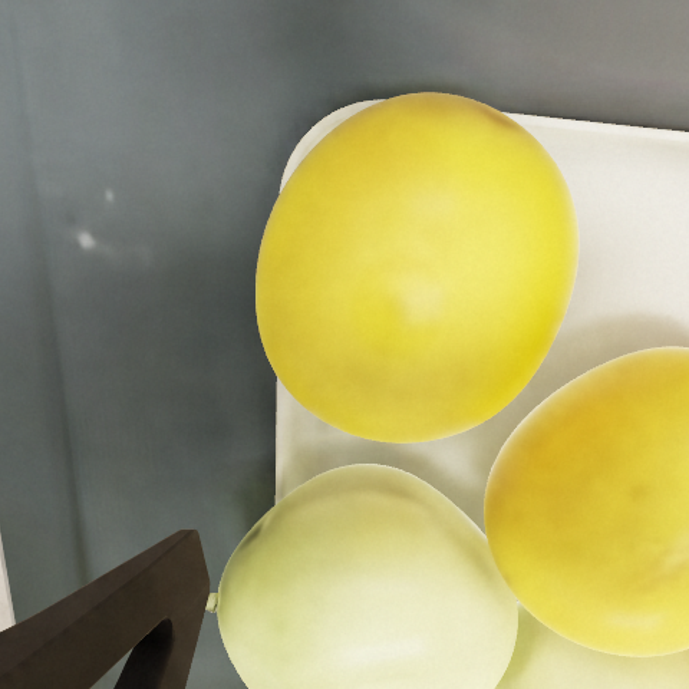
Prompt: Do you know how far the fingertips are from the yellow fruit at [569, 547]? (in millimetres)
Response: Around 56 millimeters

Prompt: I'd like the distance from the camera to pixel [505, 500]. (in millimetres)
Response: Around 174 millimeters

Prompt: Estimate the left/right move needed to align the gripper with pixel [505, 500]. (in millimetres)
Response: 15 millimeters to the right

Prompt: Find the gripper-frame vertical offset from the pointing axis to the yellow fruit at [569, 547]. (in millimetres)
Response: 31 millimeters down

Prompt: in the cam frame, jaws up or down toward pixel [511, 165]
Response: Up

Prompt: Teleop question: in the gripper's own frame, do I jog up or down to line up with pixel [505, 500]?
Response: Down

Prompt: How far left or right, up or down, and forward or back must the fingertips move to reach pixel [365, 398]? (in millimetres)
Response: 19 millimeters to the left / 13 millimeters up / 33 millimeters forward

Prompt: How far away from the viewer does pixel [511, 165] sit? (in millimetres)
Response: Around 135 millimeters

